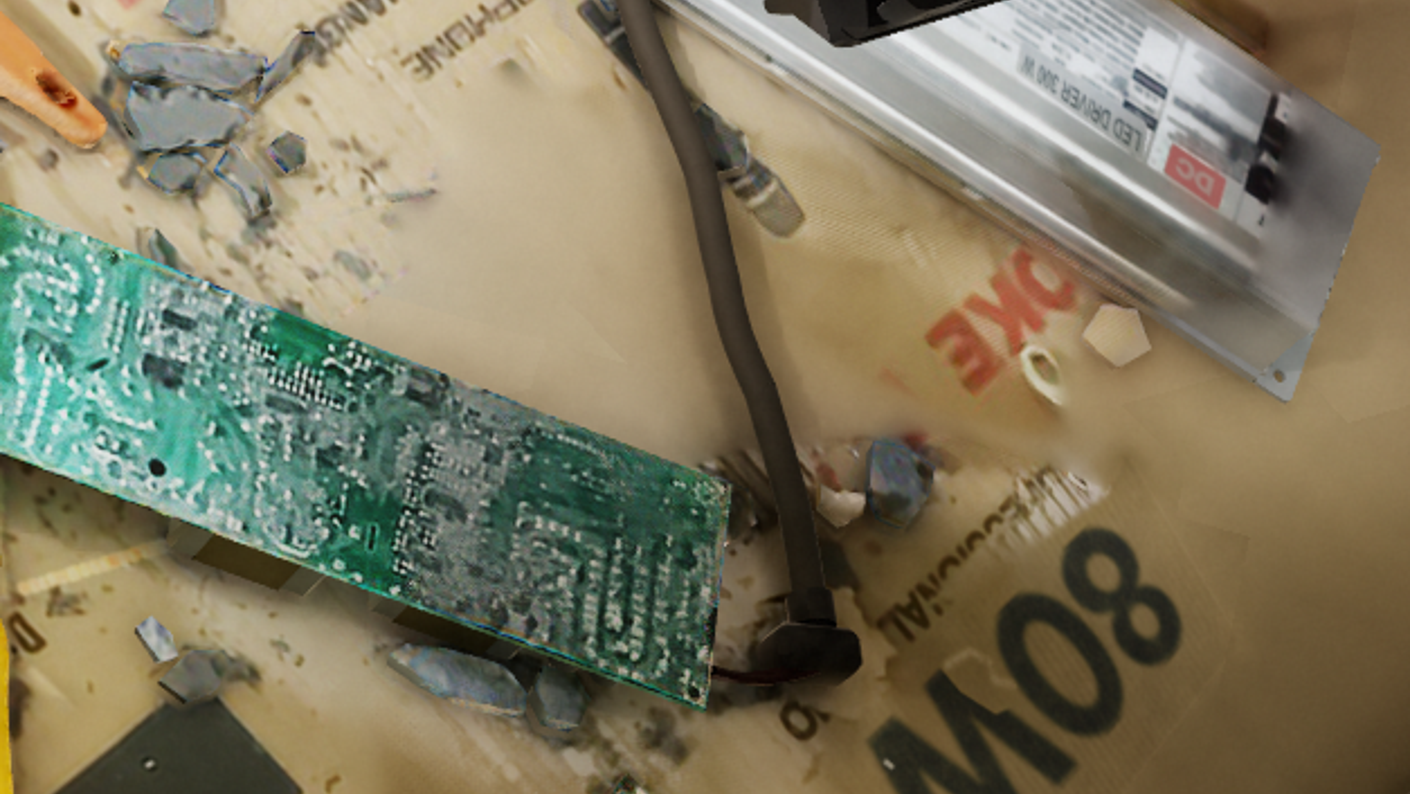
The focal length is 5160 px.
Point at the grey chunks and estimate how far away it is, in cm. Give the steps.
Pixel: (178, 113)
Endpoints: (123, 115), (244, 125)
Size in pixels = √((244 − 123)² + (125 − 115)²) = 121 px
Physical size ≈ 3.4 cm
Distance = focal length × physical size / size in pixels = 5160 × 3.4 / 121 = 145.0 cm
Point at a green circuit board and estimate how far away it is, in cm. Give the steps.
Pixel: (617, 538)
Endpoints: (299, 595), (393, 353)
Size in pixels = √((393 − 299)² + (595 − 353)²) = 260 px
Physical size ≈ 6.8 cm
Distance = focal length × physical size / size in pixels = 5160 × 6.8 / 260 = 135.0 cm
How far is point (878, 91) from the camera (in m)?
1.479
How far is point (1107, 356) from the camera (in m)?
1.489
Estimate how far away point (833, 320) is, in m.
1.451
